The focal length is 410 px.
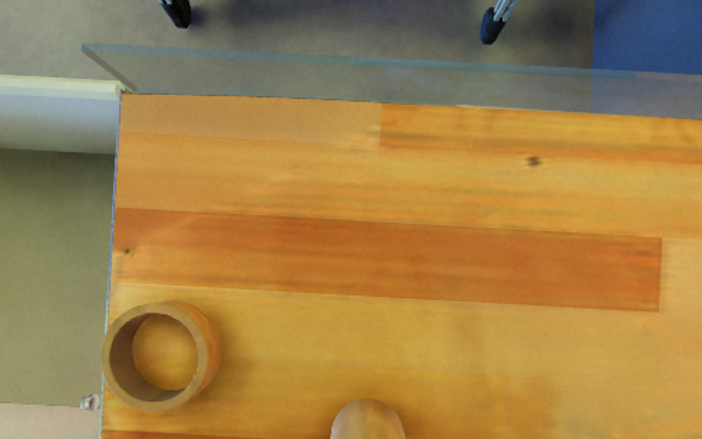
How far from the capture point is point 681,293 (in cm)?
16.1

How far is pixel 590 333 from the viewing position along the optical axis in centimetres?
15.9

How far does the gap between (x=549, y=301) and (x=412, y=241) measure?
6.0 cm

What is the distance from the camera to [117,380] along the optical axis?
144 millimetres

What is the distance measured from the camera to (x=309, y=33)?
0.75 metres

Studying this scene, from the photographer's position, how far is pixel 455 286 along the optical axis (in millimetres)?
162

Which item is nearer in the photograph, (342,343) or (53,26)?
(342,343)

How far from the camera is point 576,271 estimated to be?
0.16 metres

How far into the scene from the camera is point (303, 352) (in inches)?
6.29

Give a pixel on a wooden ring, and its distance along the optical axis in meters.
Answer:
[206, 334], 0.147 meters

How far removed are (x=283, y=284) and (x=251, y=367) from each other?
3.6cm

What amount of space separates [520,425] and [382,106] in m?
0.14

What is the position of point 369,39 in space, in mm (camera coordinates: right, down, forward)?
(33, -306, 750)

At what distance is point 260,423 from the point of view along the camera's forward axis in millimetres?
156

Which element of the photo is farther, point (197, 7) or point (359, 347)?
point (197, 7)

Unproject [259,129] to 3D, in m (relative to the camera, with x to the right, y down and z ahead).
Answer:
(-0.037, -0.035, 0.172)

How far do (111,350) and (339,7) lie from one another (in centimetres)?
73.9
